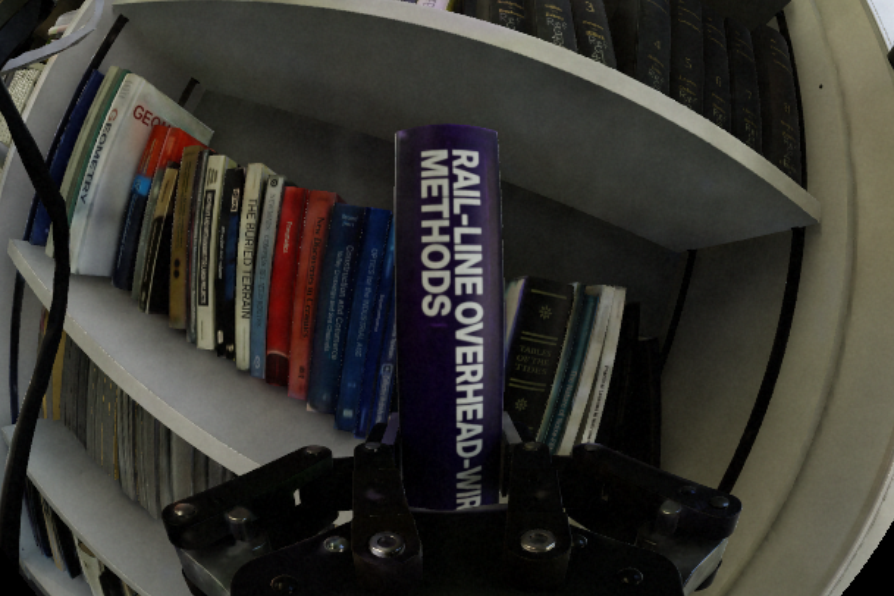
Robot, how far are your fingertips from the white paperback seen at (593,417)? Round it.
That's about 28 cm.
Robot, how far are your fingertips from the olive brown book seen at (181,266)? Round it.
That's about 40 cm.
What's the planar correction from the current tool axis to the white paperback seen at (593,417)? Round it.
Move the gripper 17 cm right and 8 cm down.
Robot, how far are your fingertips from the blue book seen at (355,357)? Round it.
That's about 21 cm.
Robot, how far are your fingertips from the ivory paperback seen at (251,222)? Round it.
That's about 34 cm.
